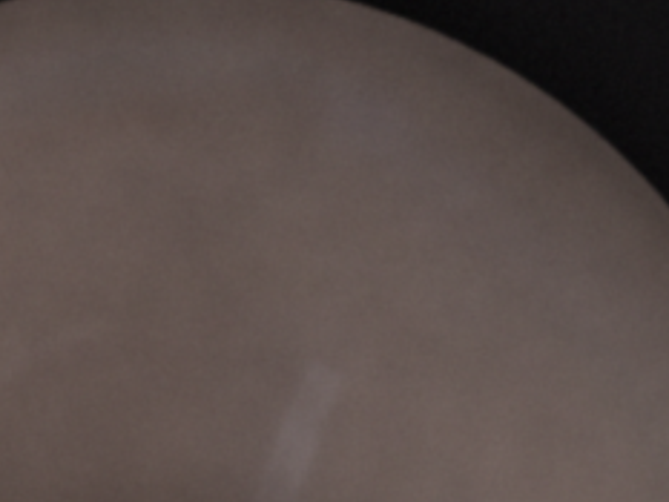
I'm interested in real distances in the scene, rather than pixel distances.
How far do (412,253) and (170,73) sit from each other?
0.026 metres

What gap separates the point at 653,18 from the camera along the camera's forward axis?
214mm

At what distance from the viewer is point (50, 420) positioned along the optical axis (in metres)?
0.146

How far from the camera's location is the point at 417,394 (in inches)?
5.91

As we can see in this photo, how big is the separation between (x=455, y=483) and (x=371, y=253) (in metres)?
0.018

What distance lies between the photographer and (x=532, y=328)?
15.7 cm

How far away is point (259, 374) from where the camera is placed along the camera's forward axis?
148mm

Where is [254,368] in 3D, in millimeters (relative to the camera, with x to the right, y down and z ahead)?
(-5, 8, 148)

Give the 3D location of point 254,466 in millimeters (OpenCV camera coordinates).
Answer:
(-5, 14, 145)

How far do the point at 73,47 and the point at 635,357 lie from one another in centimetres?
5.1

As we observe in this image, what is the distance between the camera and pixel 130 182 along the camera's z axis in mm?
156

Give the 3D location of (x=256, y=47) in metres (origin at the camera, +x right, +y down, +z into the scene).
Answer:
(-0.006, -0.016, 0.176)

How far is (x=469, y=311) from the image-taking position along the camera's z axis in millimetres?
155

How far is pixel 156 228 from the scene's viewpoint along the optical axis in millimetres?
153

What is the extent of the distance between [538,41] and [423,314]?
0.066 m

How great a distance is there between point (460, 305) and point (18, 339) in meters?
0.031

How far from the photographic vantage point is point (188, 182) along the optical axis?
0.156 meters
